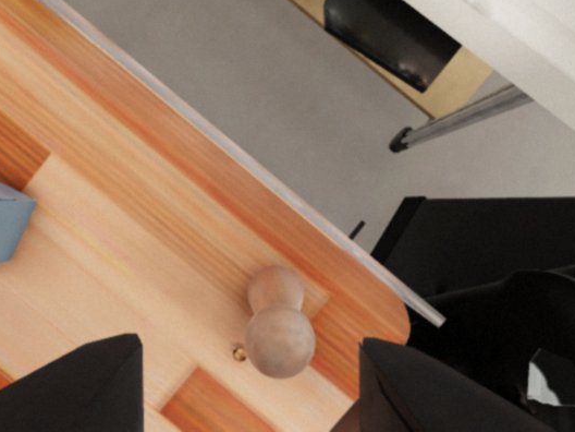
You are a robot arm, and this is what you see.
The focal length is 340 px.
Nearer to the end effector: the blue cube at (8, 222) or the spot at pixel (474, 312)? the blue cube at (8, 222)
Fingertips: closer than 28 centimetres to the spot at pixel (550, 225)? no
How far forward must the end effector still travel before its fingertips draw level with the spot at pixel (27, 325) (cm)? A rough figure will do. about 8 centimetres
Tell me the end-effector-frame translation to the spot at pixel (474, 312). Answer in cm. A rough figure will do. right 18 centimetres, down 5 centimetres, forward 21 centimetres
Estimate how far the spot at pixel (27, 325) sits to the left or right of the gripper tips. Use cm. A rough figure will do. left 10 centimetres
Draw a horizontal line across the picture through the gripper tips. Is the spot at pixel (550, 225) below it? no
